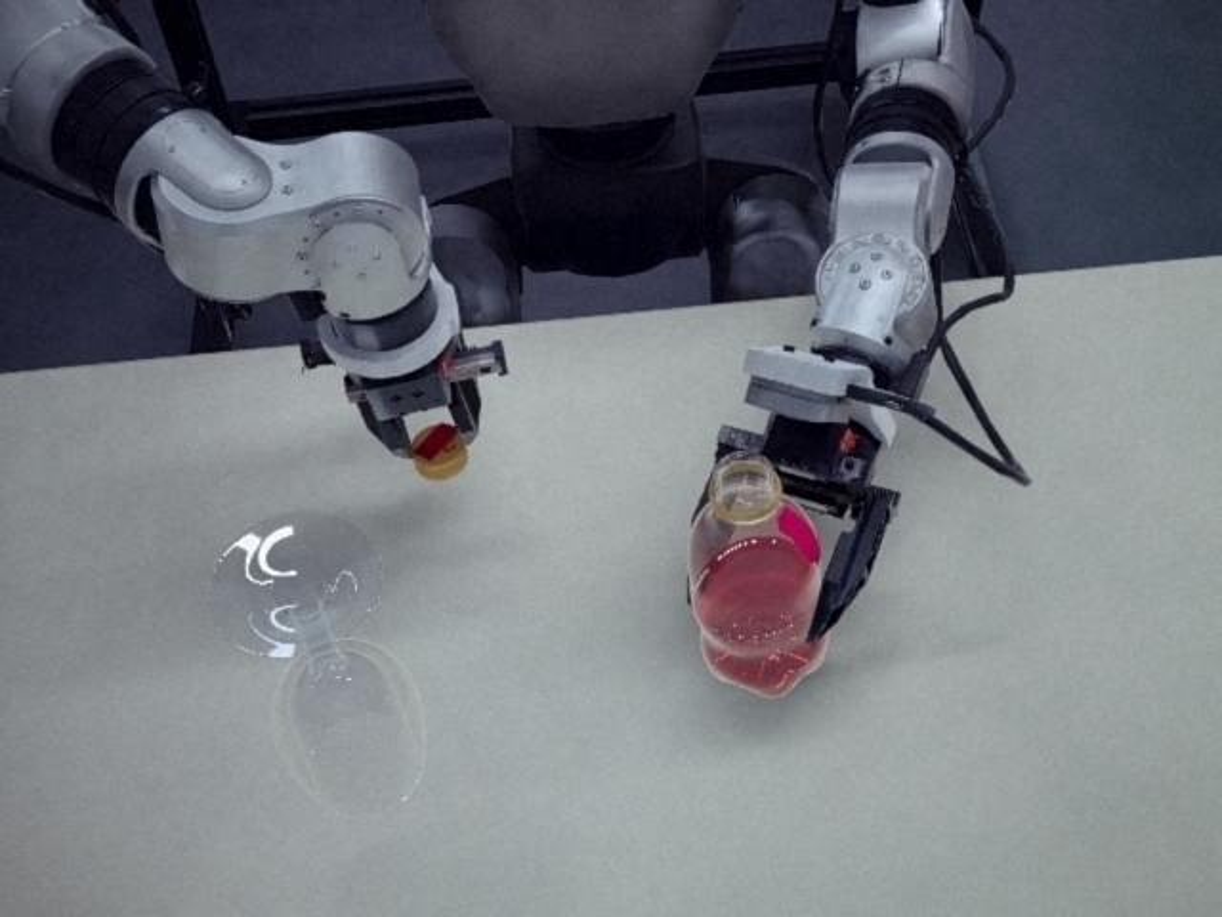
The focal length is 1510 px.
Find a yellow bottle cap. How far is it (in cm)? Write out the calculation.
Pixel: (443, 451)
Edge pixels: (430, 426), (448, 479)
Size in pixels = sqrt((448 - 430)**2 + (479 - 426)**2) = 56 px
Real size ~ 3.0 cm
Distance = focal length * real size / size in pixels = 1510 * 3.0 / 56 = 80.9 cm
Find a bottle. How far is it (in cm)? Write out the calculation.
Pixel: (739, 553)
Edge pixels: (689, 580), (818, 568)
Size in pixels = sqrt((818 - 689)**2 + (580 - 568)**2) = 130 px
Real size ~ 5.9 cm
Distance = focal length * real size / size in pixels = 1510 * 5.9 / 130 = 68.5 cm
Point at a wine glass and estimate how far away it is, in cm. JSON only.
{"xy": [348, 702], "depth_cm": 66.1}
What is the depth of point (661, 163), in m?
1.01
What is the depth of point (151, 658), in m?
0.78
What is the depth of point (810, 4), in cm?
227.0
